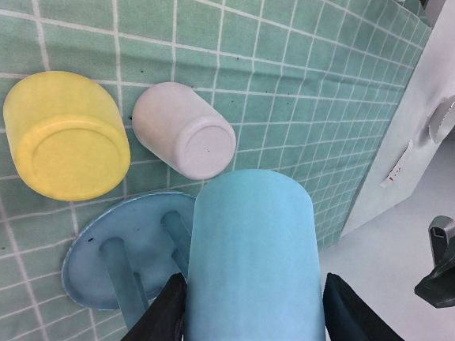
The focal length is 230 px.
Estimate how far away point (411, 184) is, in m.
1.023
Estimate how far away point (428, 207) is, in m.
1.152
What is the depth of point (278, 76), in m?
0.298
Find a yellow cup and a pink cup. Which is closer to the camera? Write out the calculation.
Yellow cup: pixel (62, 128), depth ≈ 12.5 cm
Pink cup: pixel (199, 148), depth ≈ 18.3 cm
Depths: 12.5 < 18.3
Closer to the camera: yellow cup
